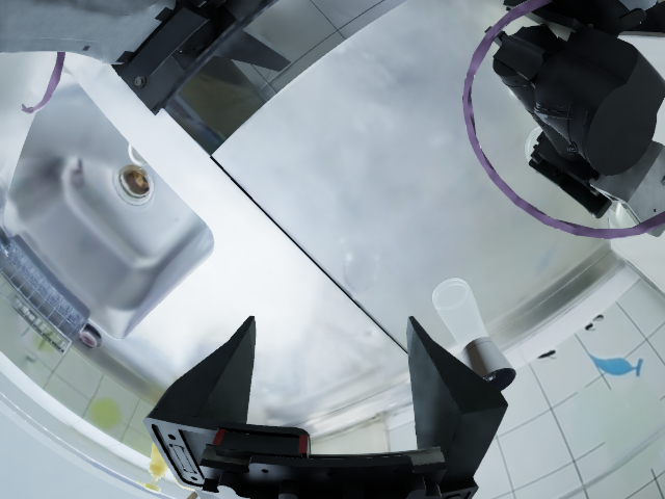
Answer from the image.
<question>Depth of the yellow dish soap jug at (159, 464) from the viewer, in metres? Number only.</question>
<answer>0.410</answer>
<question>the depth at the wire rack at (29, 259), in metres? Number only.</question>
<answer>0.393</answer>
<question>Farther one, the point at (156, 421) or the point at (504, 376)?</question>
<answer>point at (504, 376)</answer>
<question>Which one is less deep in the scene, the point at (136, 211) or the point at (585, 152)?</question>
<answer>point at (585, 152)</answer>
